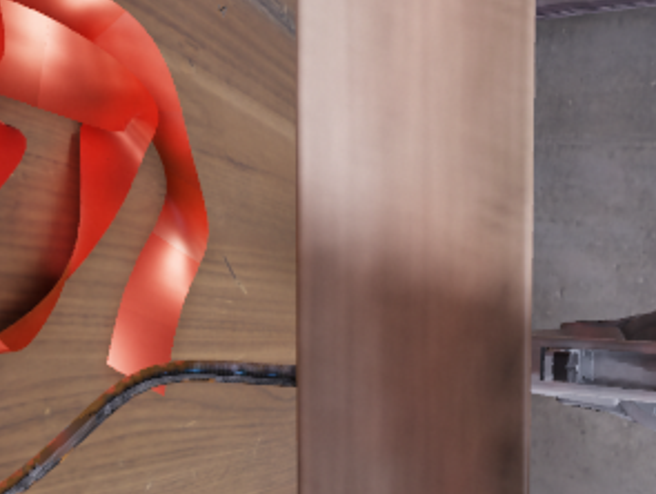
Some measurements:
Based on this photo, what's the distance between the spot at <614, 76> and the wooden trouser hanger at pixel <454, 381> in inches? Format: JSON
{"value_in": 40.0}
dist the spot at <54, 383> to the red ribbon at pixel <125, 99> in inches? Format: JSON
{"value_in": 5.9}
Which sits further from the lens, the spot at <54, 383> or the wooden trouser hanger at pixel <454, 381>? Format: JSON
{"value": "spot at <54, 383>"}
